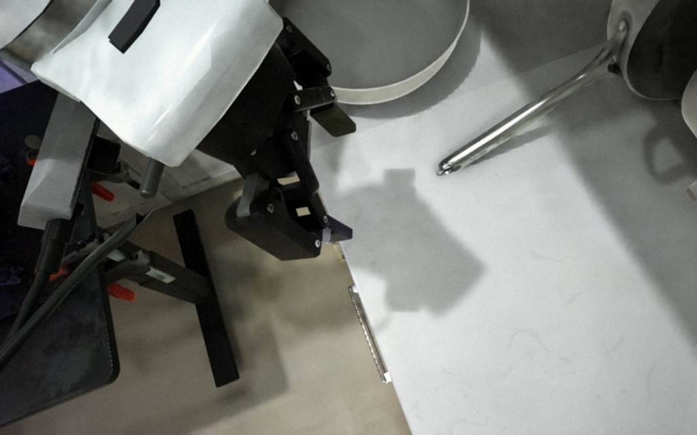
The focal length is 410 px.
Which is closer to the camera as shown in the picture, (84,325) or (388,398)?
(84,325)

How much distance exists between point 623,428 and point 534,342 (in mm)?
103

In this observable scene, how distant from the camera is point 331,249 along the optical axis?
1.46 m

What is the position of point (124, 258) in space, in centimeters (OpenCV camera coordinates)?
(-38.3, 7.0, 70.9)

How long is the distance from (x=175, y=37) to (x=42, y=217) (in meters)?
0.14

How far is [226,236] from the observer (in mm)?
1518

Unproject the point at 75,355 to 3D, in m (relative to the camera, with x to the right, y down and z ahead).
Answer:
(-0.405, 0.204, 0.613)

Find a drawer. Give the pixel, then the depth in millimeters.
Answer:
(385, 374), 566 millimeters

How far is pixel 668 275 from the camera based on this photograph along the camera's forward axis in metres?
0.43

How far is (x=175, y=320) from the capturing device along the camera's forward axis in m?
1.42

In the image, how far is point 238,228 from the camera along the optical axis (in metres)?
0.23

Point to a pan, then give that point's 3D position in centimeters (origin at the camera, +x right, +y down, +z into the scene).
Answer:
(664, 72), at (38.7, -17.8, 50.7)

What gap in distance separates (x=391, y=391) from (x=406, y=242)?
958mm

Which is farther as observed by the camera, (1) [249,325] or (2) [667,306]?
(1) [249,325]

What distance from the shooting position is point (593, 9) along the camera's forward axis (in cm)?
56.7

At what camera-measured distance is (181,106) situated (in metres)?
0.13

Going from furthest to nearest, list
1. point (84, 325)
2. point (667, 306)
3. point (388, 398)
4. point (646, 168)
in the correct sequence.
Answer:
point (388, 398) → point (84, 325) → point (646, 168) → point (667, 306)

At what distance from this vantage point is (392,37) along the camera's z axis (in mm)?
563

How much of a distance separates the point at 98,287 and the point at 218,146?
560mm
